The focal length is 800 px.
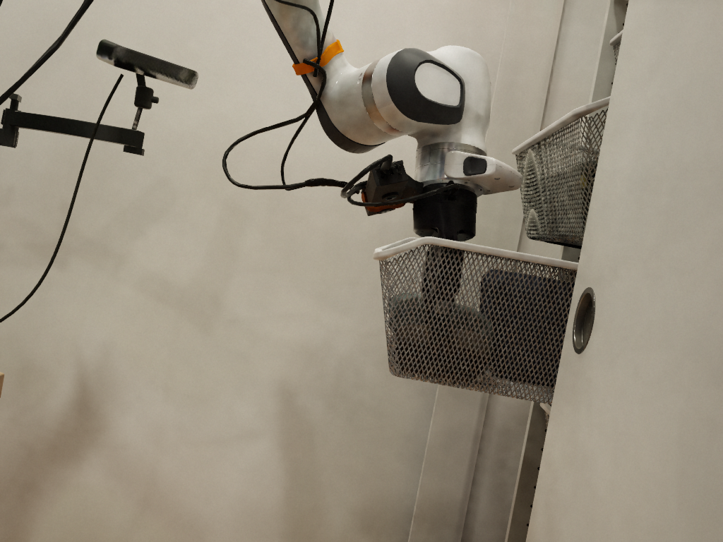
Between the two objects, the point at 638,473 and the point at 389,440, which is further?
the point at 389,440

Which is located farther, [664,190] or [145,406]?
[145,406]

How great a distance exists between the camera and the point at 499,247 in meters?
1.456

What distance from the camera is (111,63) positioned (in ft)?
3.638

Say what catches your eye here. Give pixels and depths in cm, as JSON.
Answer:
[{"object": "mesh drawer", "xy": [395, 248], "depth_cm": 86.3}]

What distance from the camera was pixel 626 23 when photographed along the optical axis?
768mm

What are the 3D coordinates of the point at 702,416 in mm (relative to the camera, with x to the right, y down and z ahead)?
(197, 84, 462)

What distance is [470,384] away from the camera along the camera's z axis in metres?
0.911

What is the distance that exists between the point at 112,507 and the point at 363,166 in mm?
786

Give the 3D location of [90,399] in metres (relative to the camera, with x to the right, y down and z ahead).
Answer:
(-0.503, 0.237, 1.481)

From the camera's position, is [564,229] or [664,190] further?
[564,229]

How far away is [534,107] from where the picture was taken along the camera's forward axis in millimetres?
1446

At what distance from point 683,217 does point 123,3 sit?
1.205 meters

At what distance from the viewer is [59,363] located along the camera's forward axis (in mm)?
1479

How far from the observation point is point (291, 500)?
1.487 m

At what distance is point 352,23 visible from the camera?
1452 mm

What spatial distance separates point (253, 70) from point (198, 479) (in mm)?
762

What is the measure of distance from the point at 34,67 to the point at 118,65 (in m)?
0.520
